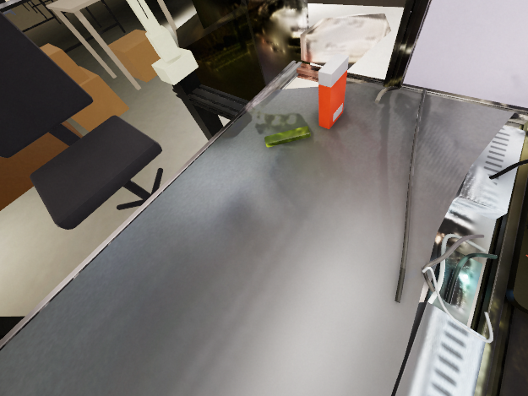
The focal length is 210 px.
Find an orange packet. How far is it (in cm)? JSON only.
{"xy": [336, 84], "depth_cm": 32.4}
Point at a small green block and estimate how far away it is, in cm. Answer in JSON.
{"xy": [279, 138], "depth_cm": 37.9}
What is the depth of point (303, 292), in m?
0.247
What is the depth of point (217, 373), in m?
0.220
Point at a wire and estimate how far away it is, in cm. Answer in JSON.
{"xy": [410, 189], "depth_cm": 28.7}
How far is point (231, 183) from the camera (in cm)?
35.7
